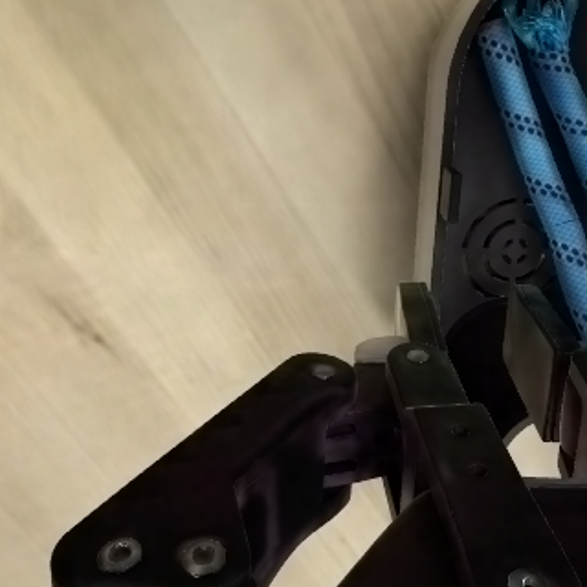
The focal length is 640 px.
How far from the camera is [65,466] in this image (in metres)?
0.29

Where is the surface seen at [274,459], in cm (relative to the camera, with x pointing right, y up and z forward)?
(-0.2, -2.4, 10.4)

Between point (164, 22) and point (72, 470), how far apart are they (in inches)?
7.36

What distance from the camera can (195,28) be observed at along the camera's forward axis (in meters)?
0.22

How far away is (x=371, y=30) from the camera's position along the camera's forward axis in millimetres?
223

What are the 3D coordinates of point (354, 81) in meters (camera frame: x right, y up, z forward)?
(0.023, 0.080, 0.231)

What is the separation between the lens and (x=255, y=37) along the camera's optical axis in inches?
8.82

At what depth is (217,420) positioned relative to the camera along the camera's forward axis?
0.354 ft

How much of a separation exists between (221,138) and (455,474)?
0.582ft

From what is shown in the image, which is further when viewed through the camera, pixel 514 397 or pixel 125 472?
pixel 125 472

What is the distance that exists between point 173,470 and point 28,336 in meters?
0.19

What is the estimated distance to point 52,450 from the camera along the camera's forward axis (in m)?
0.29

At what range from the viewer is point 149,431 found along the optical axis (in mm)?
288

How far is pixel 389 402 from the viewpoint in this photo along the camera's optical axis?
12.3 centimetres

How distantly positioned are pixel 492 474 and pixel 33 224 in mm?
210
